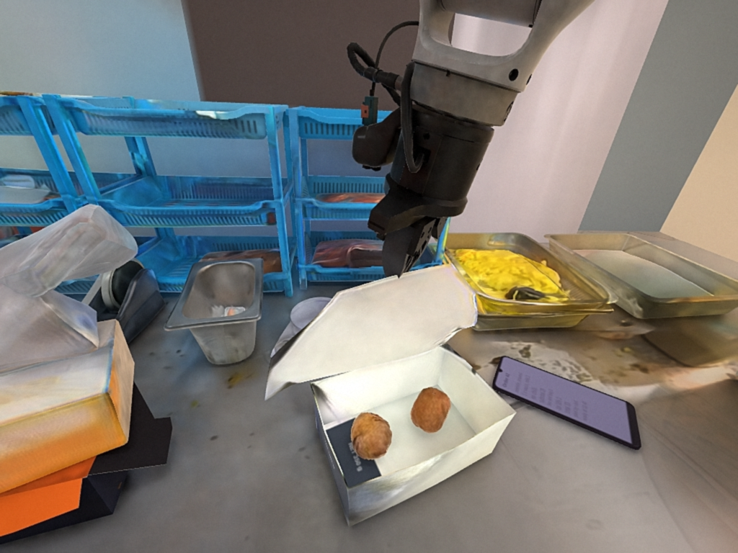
sensor-to-blue rack near (175, 261) distance (mm):
701
the phone near (553, 400) camera range (mm):
409
viewer distance to the small steel tub near (214, 300) (mm):
522
